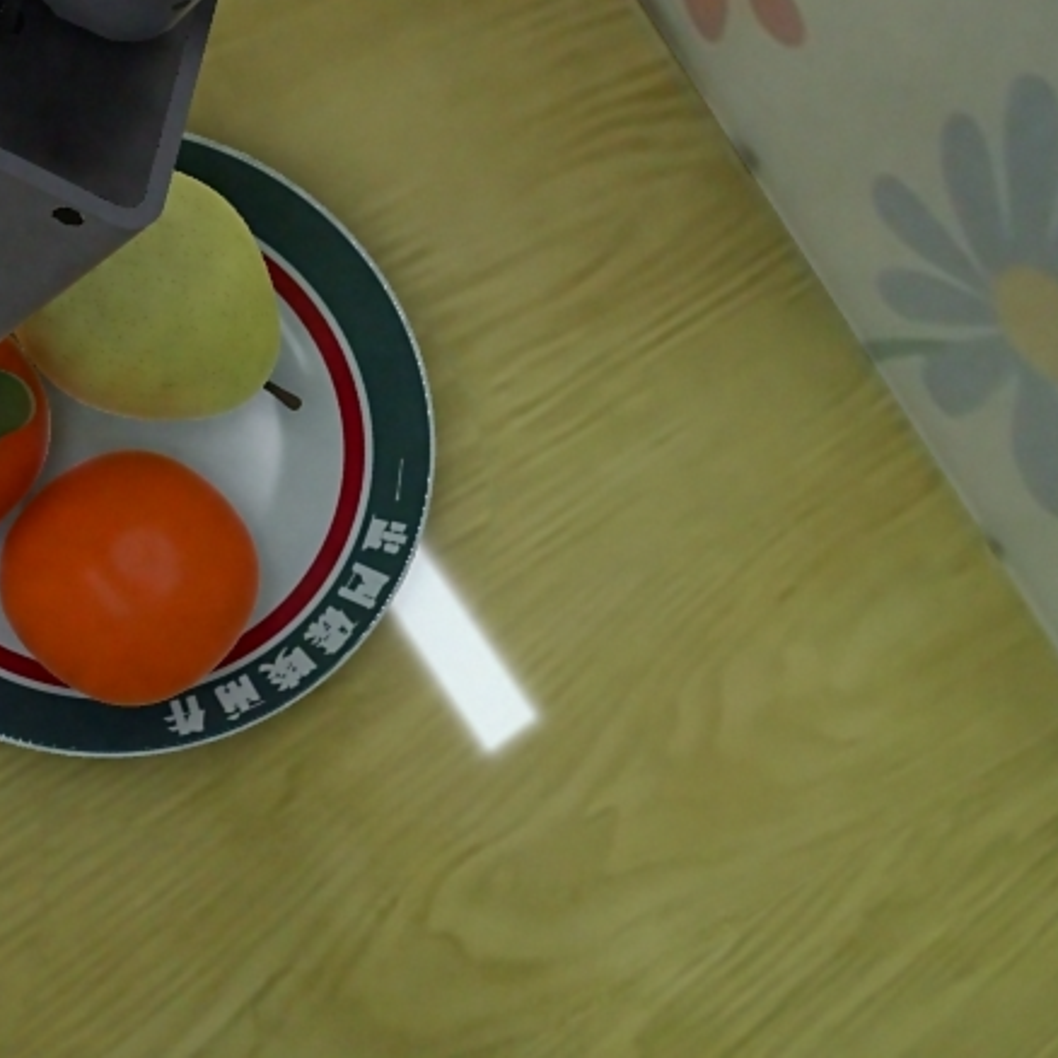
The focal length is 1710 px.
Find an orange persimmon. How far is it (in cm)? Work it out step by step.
Location: (160, 566)
Edge pixels: (42, 490), (217, 665)
Apparent size = sqrt((217 - 42)^2 + (665 - 490)^2) = 247 px
Physical size ≈ 7.0 cm
Distance from the camera = focal length * physical size / apparent size = 1710 * 7.0 / 247 = 48.5 cm
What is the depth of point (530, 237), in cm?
59.8
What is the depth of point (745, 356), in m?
0.614
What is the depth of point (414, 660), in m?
0.557
